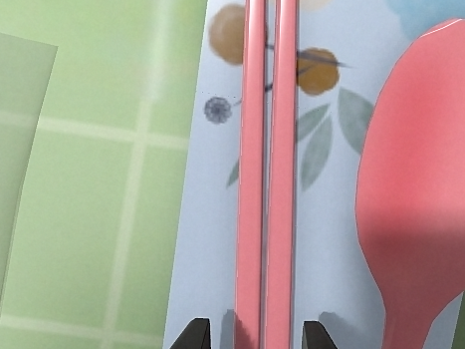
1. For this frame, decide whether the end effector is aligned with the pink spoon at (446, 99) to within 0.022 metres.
nope
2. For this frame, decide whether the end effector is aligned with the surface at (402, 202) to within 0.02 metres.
nope
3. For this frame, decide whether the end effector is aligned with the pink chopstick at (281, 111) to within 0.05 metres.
yep
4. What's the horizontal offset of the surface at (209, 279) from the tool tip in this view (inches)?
0.4 inches to the left
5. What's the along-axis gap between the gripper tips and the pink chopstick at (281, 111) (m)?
approx. 0.027 metres
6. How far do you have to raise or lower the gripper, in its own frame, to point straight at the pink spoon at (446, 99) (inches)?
1.5 inches up
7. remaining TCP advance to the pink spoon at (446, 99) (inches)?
approx. 1.1 inches
